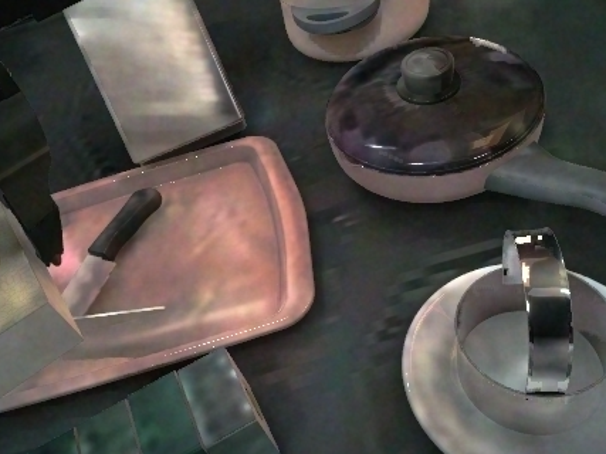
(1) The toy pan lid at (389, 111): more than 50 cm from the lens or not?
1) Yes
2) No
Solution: 2
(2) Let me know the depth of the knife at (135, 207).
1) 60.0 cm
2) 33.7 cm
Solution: 2
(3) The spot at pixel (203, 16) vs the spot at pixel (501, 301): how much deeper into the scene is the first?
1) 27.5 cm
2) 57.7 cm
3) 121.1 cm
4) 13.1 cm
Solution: 1
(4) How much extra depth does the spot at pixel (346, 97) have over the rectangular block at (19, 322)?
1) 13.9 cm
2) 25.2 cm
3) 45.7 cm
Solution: 1
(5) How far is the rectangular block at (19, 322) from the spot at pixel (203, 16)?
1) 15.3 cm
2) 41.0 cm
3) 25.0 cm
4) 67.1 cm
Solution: 2
